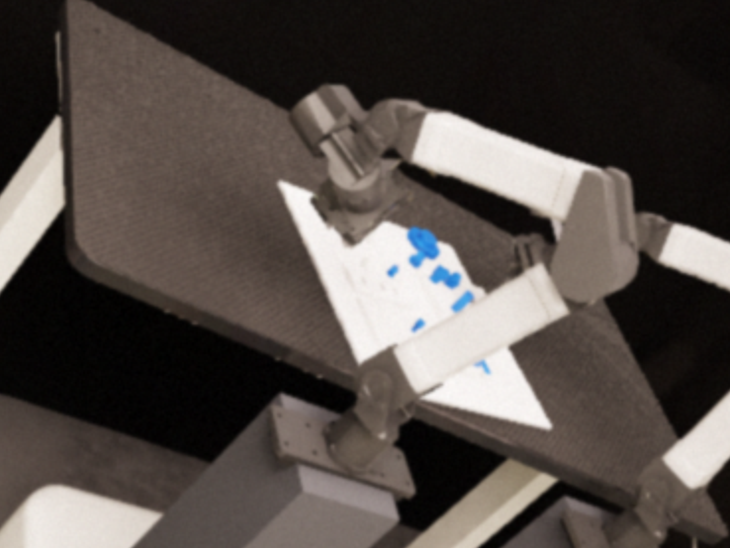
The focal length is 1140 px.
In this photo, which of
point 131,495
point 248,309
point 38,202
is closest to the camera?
point 248,309

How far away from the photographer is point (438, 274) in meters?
1.731

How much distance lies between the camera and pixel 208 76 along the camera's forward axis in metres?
1.782

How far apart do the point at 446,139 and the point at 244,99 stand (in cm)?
71.5

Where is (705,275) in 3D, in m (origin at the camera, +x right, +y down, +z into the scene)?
(0.445, 0.003, 1.495)

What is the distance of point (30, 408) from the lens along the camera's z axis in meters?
2.356

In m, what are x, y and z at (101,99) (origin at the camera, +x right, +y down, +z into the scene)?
(-0.348, -0.230, 1.505)

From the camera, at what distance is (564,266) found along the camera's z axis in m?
1.100

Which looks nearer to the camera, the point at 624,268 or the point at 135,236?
the point at 624,268

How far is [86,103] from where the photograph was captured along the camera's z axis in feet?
4.824

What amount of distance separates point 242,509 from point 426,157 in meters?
0.448

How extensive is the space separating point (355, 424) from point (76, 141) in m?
0.494

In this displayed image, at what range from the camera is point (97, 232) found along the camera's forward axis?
1.287 meters

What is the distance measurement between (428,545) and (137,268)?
1242mm

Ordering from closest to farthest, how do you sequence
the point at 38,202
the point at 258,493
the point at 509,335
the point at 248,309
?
the point at 509,335 → the point at 258,493 → the point at 248,309 → the point at 38,202

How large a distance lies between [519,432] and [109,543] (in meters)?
0.663

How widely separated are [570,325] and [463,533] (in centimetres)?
49.9

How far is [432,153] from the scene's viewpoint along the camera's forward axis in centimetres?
116.7

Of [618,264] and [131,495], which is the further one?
[131,495]

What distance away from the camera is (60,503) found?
1.765 meters

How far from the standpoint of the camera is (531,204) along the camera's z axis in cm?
113.1

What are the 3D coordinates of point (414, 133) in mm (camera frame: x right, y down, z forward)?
(51, -144, 1172)

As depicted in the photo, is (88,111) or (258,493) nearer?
(258,493)
